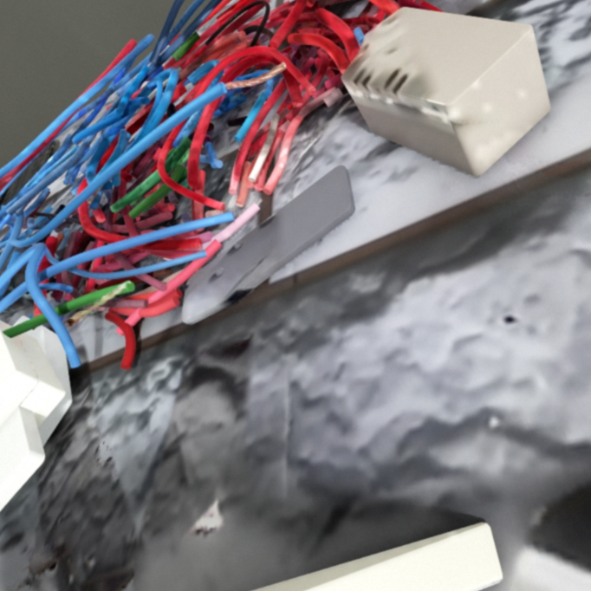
**Estimate the distance that separates the beige box at (443, 65) and the grey blanking plate at (297, 229). Answer in a sentence.**
distance from the beige box at (443, 65) to the grey blanking plate at (297, 229) is roughly 6.0 centimeters

**camera to the beige box at (443, 65) distance pls
Answer in a sentence.**
The beige box at (443, 65) has a depth from the camera of 11.2 centimeters.

**How far do you reckon the spot at pixel (461, 535) is from the spot at pixel (143, 203)? Answer in a sentence.**
The actual distance between the spot at pixel (461, 535) and the spot at pixel (143, 203) is close to 15.6 centimeters.

**Estimate how far from the lens the grey blanking plate at (297, 229) is. Answer in a sentence.**
The scene depth at the grey blanking plate at (297, 229) is 14.4 centimeters.

**Compared with the spot at pixel (185, 3), is the spot at pixel (451, 132) farther from the camera? Write 1 for yes and 0 for no.**
0

**Which is the far one, the spot at pixel (461, 535) or the spot at pixel (143, 203)? Answer in a sentence.**
Between the spot at pixel (461, 535) and the spot at pixel (143, 203), the object deeper in the scene is the spot at pixel (143, 203).

**Give me the direct distance from the spot at pixel (451, 132) to the spot at pixel (55, 52). Answer in a sentence.**
The Euclidean distance from the spot at pixel (451, 132) to the spot at pixel (55, 52) measures 143.4 centimeters.

**Is the spot at pixel (219, 20) further back in the scene than the spot at pixel (55, 52)? Write 1 for yes and 0 for no.**
0

